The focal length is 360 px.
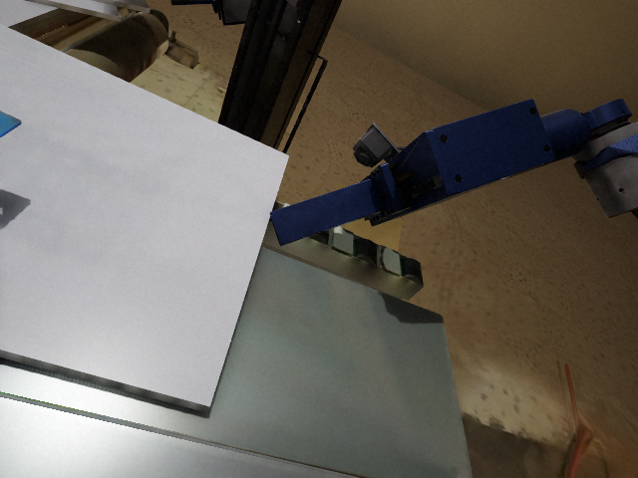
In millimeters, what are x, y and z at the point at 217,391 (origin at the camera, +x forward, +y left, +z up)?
(190, 54, -81)

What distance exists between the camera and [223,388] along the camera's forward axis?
0.19 m

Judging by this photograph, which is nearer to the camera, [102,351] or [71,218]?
[102,351]

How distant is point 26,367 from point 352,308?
190 mm

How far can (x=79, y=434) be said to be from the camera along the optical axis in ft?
0.45

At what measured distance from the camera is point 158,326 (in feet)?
0.62

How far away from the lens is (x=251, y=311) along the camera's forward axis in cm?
22.9

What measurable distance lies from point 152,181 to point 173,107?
0.10 metres

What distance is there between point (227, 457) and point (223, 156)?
225 mm

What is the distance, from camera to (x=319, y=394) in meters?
0.21

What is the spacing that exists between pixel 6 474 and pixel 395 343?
21.6 centimetres

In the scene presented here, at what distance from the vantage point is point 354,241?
0.33 m

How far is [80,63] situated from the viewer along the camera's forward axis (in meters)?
0.30

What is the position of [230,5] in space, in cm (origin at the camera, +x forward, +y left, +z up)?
(80.1, 19.8, 52.4)

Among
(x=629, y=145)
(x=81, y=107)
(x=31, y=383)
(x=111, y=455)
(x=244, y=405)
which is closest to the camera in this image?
(x=111, y=455)

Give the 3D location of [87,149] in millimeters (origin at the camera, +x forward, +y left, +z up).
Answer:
(244, 159, 61)

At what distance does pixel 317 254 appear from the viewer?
0.32 metres

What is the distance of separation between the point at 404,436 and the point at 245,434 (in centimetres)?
9.9

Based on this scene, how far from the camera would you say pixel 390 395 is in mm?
233

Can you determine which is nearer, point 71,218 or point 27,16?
point 71,218

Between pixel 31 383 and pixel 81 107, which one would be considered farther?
pixel 81 107

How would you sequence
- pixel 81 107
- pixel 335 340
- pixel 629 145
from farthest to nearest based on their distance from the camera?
pixel 629 145 > pixel 81 107 > pixel 335 340

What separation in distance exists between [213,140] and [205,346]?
0.19m
